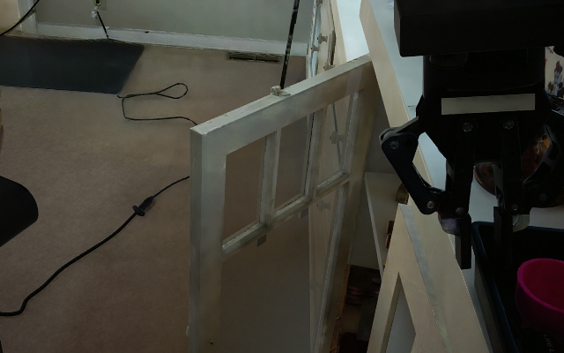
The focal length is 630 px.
Between the spot at (471, 63) and the spot at (135, 246), which is at greater depth? Tell me briefly.
The spot at (135, 246), by depth.
Between the spot at (23, 310) and the spot at (410, 236), which is at greater depth? Tell me briefly.
The spot at (23, 310), by depth.
Between the spot at (532, 249) and the spot at (102, 347), which is at greater depth? Tell me briefly.
The spot at (102, 347), by depth.
I want to know how far the spot at (448, 199) is from the camera. Tell me briefly.
Maybe 0.419 meters.
distance from the spot at (102, 347) to the spot at (410, 236)? Tell me briefly.
The distance is about 1.331 meters.
How much is the distance from the spot at (448, 199) to the spot at (23, 310)? Tell me briefly.
Best guess: 1.762 meters.
